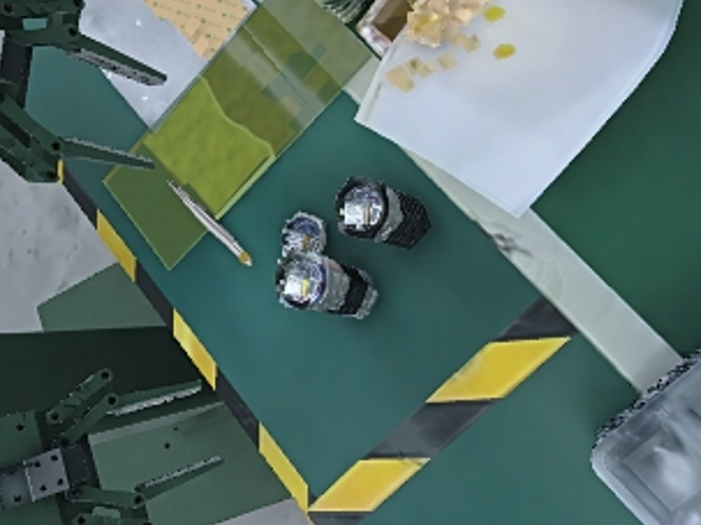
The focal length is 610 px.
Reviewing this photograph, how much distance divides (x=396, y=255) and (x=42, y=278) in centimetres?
149.0

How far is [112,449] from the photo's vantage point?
1221 millimetres

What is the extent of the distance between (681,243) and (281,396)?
0.375 meters

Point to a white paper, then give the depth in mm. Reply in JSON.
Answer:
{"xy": [591, 10], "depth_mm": 451}

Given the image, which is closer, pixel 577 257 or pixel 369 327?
pixel 577 257

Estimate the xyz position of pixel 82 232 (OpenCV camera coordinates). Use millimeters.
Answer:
(-721, -77, 1699)

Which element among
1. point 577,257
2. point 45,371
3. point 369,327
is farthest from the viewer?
point 45,371

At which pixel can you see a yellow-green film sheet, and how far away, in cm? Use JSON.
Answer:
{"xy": [202, 142], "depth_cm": 64.1}

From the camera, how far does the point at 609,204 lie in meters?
0.487

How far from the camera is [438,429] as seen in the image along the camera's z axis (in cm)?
52.8

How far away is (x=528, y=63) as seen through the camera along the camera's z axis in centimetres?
46.6

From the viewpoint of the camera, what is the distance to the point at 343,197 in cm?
48.5

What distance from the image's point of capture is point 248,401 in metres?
0.603

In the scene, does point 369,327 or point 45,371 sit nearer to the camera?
point 369,327

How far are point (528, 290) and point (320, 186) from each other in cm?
21.7

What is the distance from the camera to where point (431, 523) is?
1.722ft

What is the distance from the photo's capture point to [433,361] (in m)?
0.533

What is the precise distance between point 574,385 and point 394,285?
0.574 ft

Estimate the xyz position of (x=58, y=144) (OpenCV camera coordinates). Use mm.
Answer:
(-197, -79, 430)
